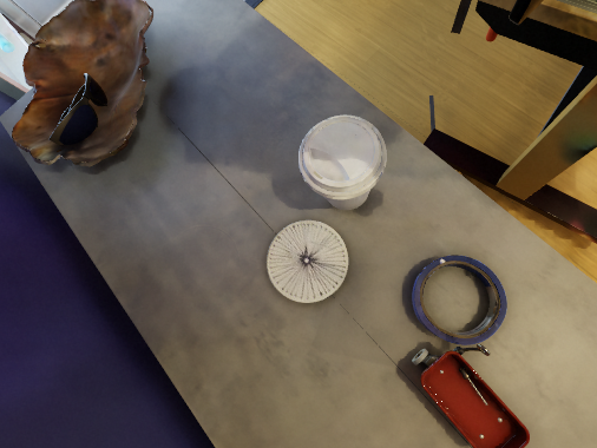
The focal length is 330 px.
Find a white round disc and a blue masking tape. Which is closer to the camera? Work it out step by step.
White round disc: pixel (296, 271), depth ≈ 41.8 cm
Blue masking tape: pixel (486, 278), depth ≈ 36.4 cm
Depths: 36.4 < 41.8
Closer to the camera: blue masking tape
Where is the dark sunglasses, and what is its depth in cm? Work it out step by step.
Location: (78, 119)
Endpoints: (66, 144), (98, 85)
Size in the image = √((98 - 66)² + (144 - 85)²) = 67 px
Physical size ≈ 10.6 cm
Distance from the camera = focal length × physical size / size in the image = 330 × 10.6 / 67 = 52.2 cm
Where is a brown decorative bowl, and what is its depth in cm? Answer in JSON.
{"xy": [84, 25], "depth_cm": 56.3}
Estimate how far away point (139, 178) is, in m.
0.50
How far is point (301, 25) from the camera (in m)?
1.46
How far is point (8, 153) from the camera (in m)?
0.61
